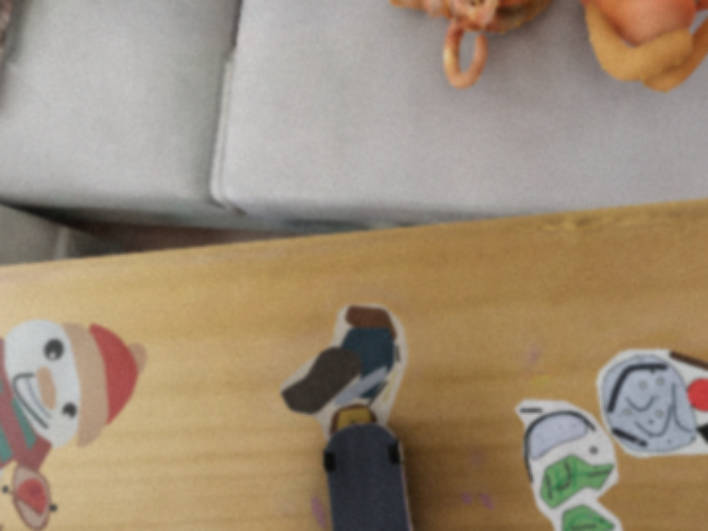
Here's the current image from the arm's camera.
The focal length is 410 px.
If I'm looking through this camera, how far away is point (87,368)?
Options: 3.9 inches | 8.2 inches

8.2 inches

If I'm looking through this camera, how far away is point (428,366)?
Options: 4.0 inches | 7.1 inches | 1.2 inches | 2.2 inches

7.1 inches

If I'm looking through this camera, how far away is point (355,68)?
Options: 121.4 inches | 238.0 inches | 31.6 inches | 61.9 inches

31.6 inches

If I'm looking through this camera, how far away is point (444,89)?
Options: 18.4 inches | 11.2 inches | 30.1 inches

30.1 inches

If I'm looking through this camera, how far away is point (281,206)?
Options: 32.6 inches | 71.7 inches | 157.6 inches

32.6 inches

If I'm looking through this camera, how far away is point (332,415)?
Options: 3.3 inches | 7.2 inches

7.2 inches

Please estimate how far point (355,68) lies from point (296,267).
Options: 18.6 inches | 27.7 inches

27.7 inches

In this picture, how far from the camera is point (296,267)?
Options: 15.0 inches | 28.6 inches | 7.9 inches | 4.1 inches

7.9 inches

